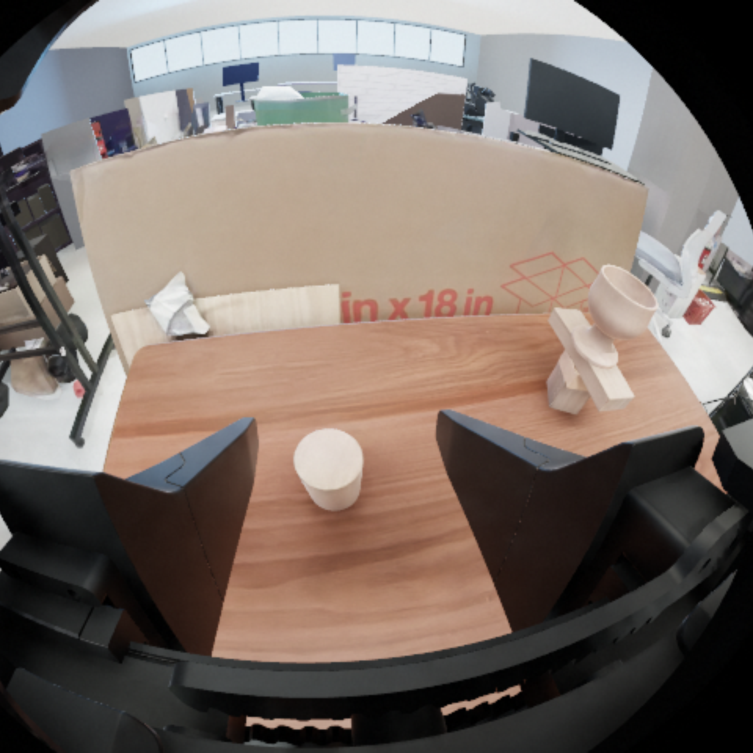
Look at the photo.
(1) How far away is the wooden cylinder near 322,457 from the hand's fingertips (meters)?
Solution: I'd put it at 0.047 meters.
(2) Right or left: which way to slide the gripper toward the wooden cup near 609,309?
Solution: Looks like right.
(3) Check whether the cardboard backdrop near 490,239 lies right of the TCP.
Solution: Yes.
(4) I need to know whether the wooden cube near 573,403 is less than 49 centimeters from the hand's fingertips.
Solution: Yes.
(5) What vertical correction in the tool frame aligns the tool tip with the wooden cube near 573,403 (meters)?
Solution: Move the gripper 0.042 meters down.
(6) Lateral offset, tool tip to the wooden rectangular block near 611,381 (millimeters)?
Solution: About 185 millimeters to the right.
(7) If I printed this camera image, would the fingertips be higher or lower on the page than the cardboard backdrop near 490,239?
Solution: The fingertips are lower in the camera image.
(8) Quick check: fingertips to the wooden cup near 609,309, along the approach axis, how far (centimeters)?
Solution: Still 6.0 centimeters.
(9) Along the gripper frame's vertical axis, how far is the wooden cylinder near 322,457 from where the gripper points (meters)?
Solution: Shift 0.032 meters down.
